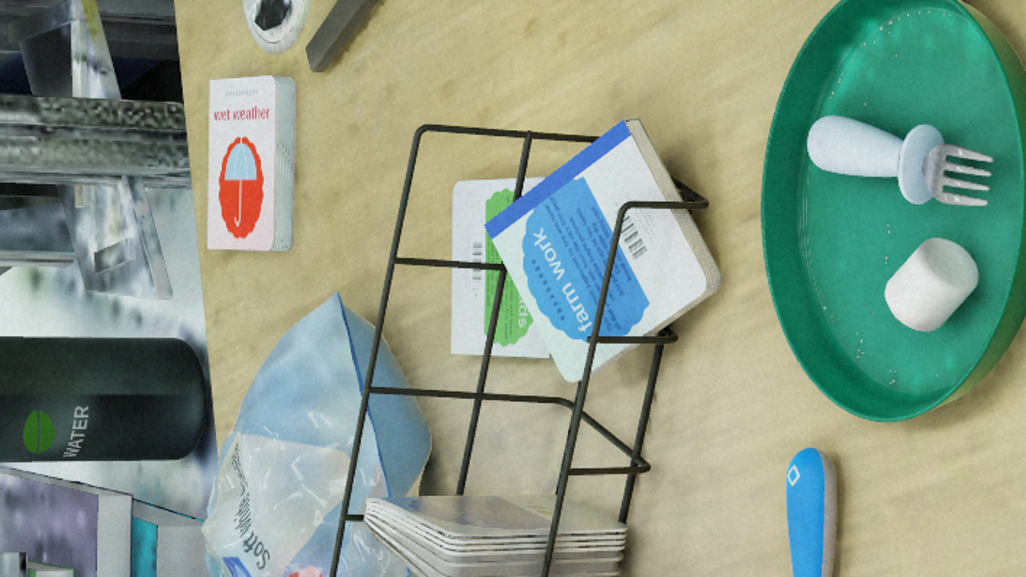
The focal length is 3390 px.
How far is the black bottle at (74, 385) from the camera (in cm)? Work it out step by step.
Real size ≈ 7.8 cm
Edges: (74, 336), (74, 460)
Size in pixels = 460 - 336 = 124 px
Distance = focal length × real size / size in pixels = 3390 × 7.8 / 124 = 213.2 cm
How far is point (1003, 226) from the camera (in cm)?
138.1
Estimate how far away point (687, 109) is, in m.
1.58
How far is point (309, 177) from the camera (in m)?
1.92
